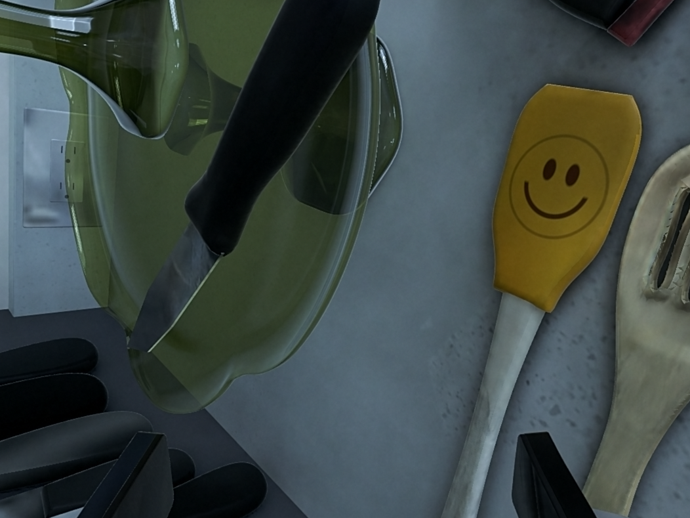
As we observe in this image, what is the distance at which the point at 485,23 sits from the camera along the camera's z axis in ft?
0.90

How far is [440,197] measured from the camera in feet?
0.98

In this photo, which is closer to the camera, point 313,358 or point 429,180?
point 429,180

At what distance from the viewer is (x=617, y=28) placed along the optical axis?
21.3 cm

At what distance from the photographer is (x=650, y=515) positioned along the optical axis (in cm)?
22.6

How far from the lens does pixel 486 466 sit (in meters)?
0.27

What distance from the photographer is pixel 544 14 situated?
0.822 feet

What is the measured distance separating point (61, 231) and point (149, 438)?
0.56 m

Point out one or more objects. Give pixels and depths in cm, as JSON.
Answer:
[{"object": "kitchen utensil", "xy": [584, 133], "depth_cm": 22.9}, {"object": "black handle", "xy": [227, 488], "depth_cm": 39.8}, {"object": "wooden slotted spoon", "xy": [670, 325], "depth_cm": 21.1}, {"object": "black handled knife", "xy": [302, 38], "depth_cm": 16.6}, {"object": "glass stand", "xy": [127, 33], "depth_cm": 26.2}]

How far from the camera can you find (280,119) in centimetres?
18.4

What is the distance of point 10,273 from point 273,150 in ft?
1.78

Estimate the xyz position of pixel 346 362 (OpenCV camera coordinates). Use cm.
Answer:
(0.1, 6.9, 36.4)

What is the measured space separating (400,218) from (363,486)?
0.18 m

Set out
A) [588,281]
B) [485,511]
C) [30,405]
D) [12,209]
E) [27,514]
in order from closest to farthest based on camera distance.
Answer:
[588,281], [485,511], [27,514], [30,405], [12,209]

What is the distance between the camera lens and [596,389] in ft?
0.79

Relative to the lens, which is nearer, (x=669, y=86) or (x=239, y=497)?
(x=669, y=86)

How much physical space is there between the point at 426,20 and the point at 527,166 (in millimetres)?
109

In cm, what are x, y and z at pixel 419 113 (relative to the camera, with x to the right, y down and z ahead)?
(4.2, -8.1, 30.7)
